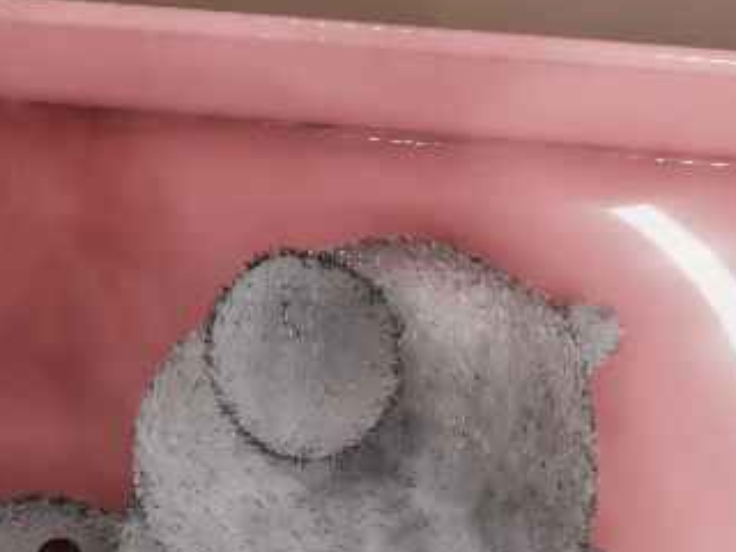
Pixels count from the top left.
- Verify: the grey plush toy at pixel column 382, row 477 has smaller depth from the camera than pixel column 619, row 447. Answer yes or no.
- yes
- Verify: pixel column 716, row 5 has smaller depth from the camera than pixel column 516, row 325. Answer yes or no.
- no
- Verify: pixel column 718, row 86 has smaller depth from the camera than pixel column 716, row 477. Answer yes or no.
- yes
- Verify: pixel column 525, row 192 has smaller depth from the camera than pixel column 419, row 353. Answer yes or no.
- no
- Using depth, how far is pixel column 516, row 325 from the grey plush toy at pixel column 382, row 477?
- Straight line: 4.4 centimetres.
